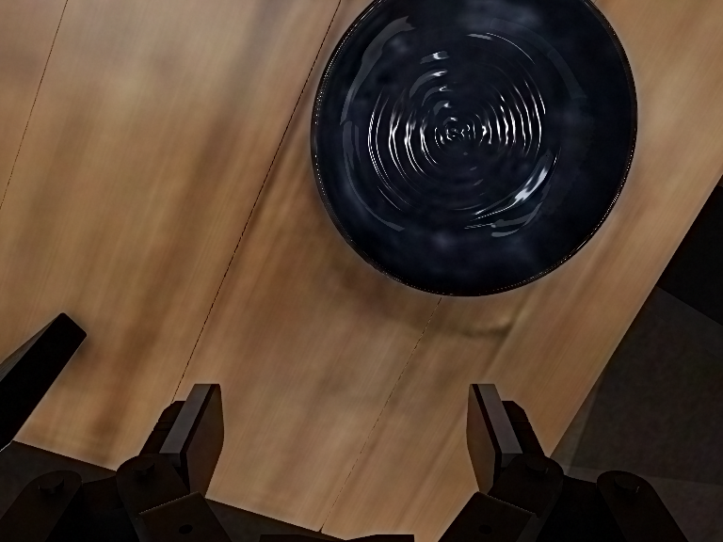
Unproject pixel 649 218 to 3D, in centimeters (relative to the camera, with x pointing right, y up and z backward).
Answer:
(21.3, 3.9, -46.7)

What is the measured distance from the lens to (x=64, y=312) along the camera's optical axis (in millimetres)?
439

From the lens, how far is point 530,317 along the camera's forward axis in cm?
48.2

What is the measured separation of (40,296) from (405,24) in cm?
30.3

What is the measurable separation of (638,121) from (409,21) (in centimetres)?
18.2

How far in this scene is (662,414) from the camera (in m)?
1.153

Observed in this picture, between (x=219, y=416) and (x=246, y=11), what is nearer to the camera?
(x=219, y=416)

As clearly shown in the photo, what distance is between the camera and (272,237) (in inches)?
17.28

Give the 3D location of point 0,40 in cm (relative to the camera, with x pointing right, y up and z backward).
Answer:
(-21.8, 13.9, -38.1)

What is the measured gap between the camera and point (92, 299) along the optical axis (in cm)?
43.8

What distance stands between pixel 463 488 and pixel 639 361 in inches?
28.05

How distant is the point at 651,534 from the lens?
125 millimetres

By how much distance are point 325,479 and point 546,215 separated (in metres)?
0.269

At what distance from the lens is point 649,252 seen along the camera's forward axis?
18.75 inches

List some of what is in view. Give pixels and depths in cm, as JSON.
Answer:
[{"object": "dark blue dish", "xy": [485, 194], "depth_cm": 43.7}]

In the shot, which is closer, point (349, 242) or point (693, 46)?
point (349, 242)

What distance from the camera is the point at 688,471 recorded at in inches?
47.32

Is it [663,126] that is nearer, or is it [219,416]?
[219,416]
